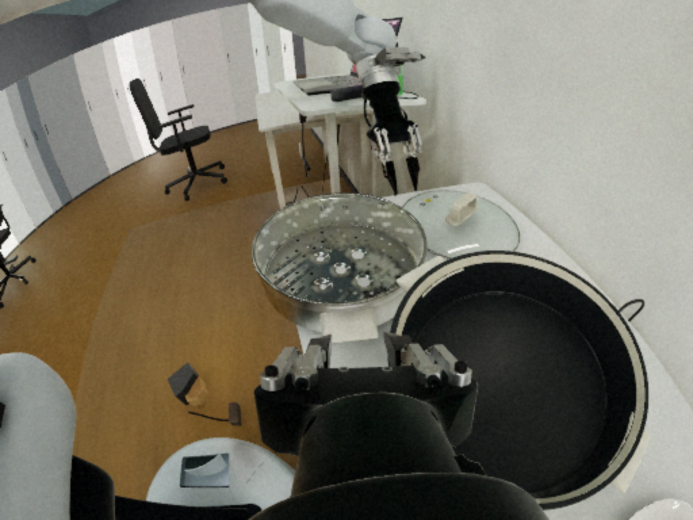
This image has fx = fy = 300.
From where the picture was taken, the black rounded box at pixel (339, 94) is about 72.2 cm away.
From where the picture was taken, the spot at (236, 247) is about 181.3 cm away.
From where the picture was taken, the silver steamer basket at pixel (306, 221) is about 62.8 cm away.
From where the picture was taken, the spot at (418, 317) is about 32.6 cm away.
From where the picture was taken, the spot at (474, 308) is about 35.5 cm away.
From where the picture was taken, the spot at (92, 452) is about 79.7 cm away.
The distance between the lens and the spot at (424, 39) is 83.3 cm.
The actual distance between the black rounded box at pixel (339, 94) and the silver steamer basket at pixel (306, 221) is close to 38.1 cm.
